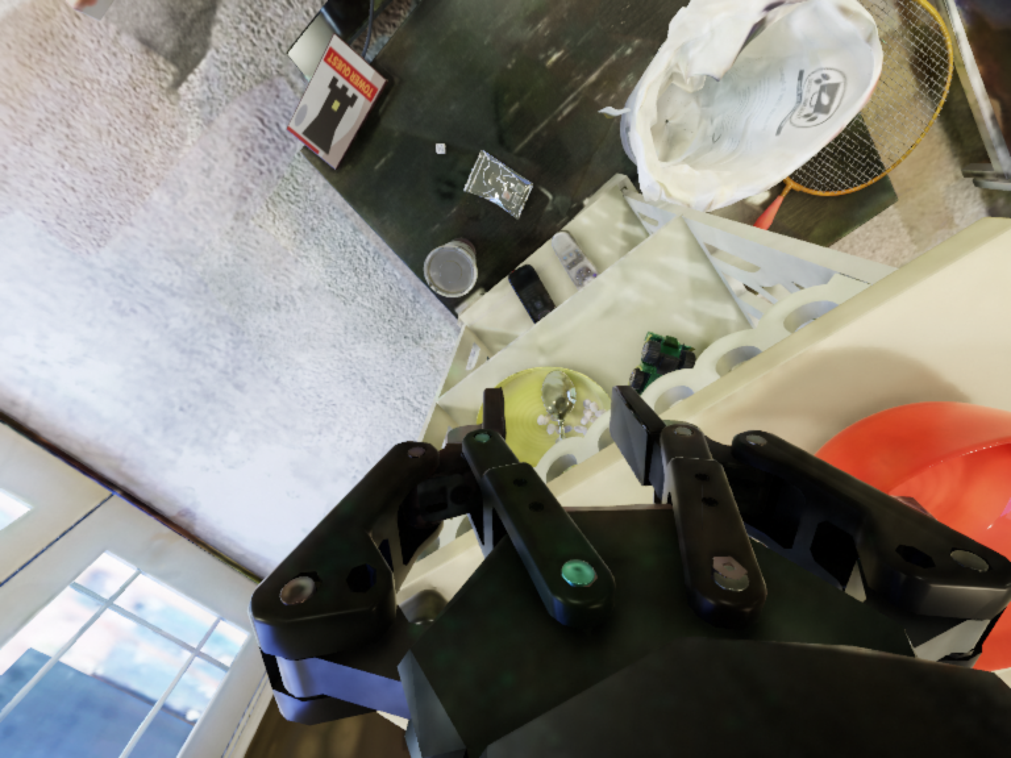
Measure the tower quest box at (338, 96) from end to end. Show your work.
Real size ≈ 17.9 cm
Endpoints: (309, 148), (361, 56)
Size in pixels = √((361 − 309)² + (148 − 56)²) = 106 px
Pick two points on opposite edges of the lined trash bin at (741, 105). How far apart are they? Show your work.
Real size ≈ 24.9 cm
Endpoints: (634, 105), (864, 105)
Size in pixels = 864 − 634 = 230 px
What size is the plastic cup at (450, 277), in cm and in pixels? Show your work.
Real size ≈ 10.0 cm
Endpoints: (450, 241), (450, 297)
Size in pixels = 297 − 241 = 56 px
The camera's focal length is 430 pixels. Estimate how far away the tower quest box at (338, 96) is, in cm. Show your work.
Distance from the camera = focal length × real size ÷ size in pixels = 430 × 17.9 ÷ 106 = 72.6 cm
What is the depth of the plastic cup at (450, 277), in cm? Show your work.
Distance from the camera = focal length × real size ÷ size in pixels = 430 × 10.0 ÷ 56 = 76.8 cm
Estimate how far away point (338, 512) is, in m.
0.093
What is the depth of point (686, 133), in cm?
75.1
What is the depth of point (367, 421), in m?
1.542
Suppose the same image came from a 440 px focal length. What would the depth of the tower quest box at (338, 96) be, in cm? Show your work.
Distance from the camera = focal length × real size ÷ size in pixels = 440 × 17.9 ÷ 106 = 74.3 cm
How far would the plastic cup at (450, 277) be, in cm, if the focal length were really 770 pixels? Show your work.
Distance from the camera = focal length × real size ÷ size in pixels = 770 × 10.0 ÷ 56 = 137.5 cm
